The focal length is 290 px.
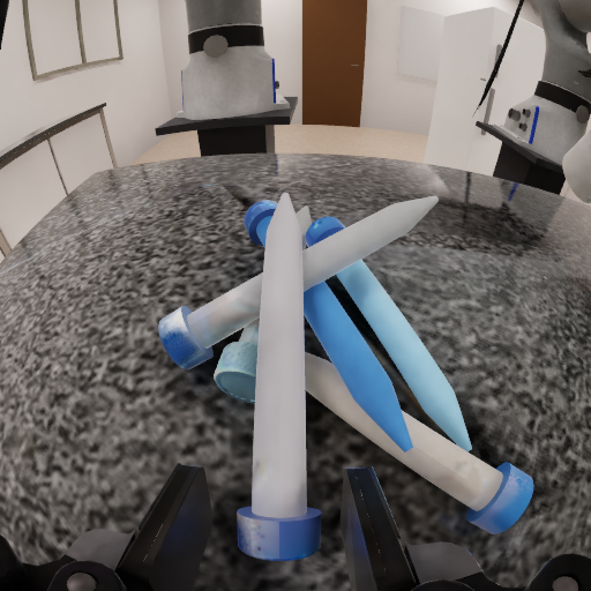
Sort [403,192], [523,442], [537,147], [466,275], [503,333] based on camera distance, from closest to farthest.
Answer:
[523,442] < [503,333] < [466,275] < [403,192] < [537,147]

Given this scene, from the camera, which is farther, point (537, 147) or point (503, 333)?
point (537, 147)

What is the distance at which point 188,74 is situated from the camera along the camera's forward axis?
0.329 m

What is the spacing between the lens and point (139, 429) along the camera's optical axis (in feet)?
0.290

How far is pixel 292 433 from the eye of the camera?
0.224 feet

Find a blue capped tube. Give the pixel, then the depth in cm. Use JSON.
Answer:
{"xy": [261, 526], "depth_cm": 5.2}

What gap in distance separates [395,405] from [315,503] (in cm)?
3.9

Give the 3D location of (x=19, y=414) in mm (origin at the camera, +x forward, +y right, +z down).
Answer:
(83, -125, 54)

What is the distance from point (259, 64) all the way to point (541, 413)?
471mm

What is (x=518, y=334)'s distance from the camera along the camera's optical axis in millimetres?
116

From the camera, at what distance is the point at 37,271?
0.501 feet

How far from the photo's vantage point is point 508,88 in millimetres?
913

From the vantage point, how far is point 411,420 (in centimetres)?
8.0

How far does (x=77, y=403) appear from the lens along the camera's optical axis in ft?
0.303

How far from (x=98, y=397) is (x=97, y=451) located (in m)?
0.023

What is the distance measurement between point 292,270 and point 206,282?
0.215 feet

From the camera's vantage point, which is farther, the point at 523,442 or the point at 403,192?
the point at 403,192

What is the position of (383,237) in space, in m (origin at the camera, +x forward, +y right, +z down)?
(0.107, 0.033, -0.022)
